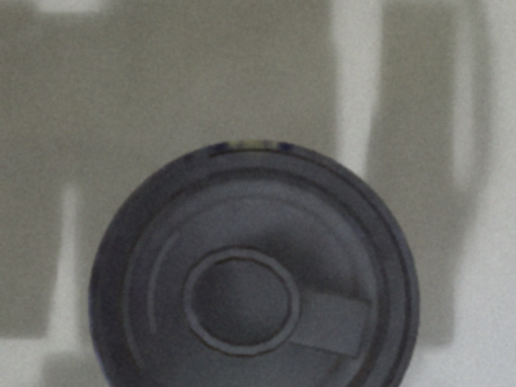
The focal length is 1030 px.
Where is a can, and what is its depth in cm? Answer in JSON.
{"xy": [216, 263], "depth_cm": 16.8}
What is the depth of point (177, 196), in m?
0.168
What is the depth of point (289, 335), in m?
0.167
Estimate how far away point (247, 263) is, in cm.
17.0
